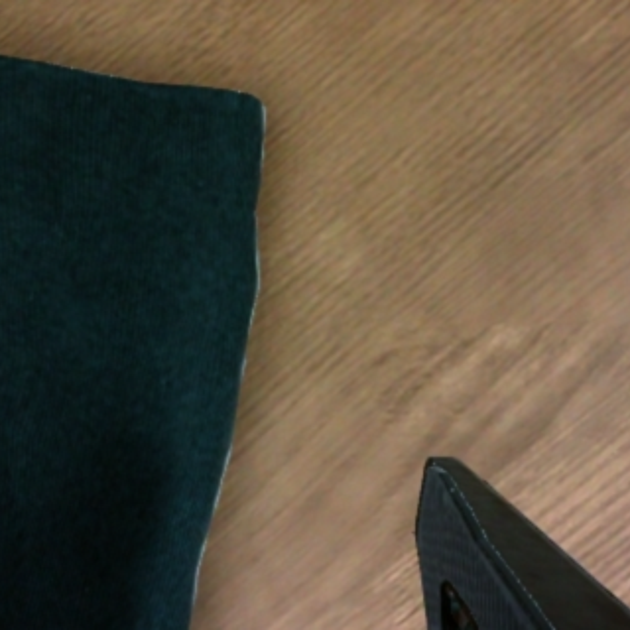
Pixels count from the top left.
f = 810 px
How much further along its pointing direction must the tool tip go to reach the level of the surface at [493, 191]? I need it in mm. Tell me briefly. 78 mm or so.
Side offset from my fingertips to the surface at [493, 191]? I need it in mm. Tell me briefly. Just about 56 mm to the right.
